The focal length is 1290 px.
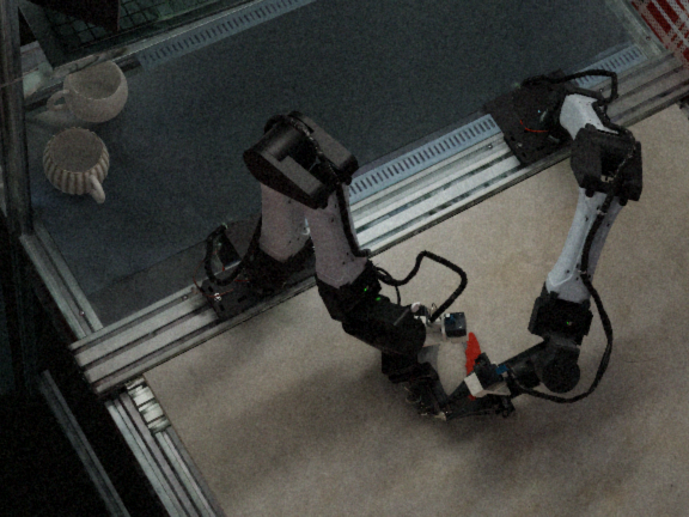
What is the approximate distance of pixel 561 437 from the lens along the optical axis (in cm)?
205.0

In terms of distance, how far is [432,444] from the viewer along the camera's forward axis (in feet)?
6.580

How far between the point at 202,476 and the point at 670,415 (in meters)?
0.765

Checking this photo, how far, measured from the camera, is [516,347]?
210.2 cm

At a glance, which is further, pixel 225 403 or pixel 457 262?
pixel 457 262

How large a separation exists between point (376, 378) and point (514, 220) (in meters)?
0.388

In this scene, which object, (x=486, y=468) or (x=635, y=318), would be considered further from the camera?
(x=635, y=318)

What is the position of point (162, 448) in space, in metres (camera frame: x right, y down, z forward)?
(-0.273, 0.284, 1.948)

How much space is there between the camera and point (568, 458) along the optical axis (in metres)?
2.037

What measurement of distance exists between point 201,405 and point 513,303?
0.545 metres

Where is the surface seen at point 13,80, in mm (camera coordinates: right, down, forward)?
(-415, -223, 1640)

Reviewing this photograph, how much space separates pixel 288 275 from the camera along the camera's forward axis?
76.38 inches

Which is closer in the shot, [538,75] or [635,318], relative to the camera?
[635,318]

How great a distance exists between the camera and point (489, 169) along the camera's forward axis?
223.7 cm

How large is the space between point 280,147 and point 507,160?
0.660m

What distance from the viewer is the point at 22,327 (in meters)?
2.412

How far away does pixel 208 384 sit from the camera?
1.981 m
